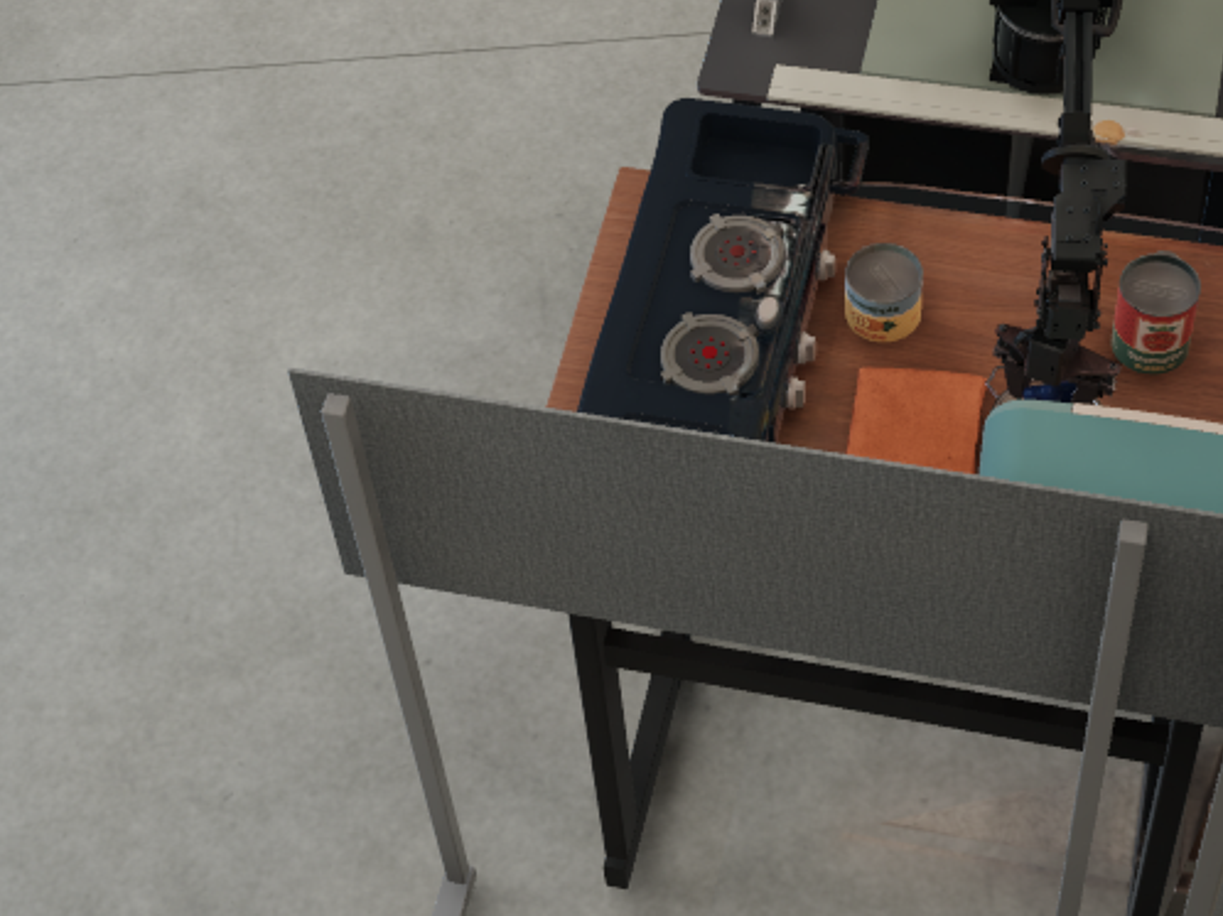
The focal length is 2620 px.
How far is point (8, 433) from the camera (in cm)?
314.0
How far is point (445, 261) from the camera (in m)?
3.225
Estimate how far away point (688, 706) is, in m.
2.826
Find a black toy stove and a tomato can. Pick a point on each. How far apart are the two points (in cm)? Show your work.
Black toy stove: at (723, 327), depth ≈ 221.3 cm
Tomato can: at (1157, 310), depth ≈ 214.0 cm
Offset in the image plane ≈ 34.9 cm
Depth offset = 221.3 − 214.0 = 7.3 cm
Total distance = √(offset in the image plane² + depth offset²) = √(34.9² + 7.3²) = 35.7 cm
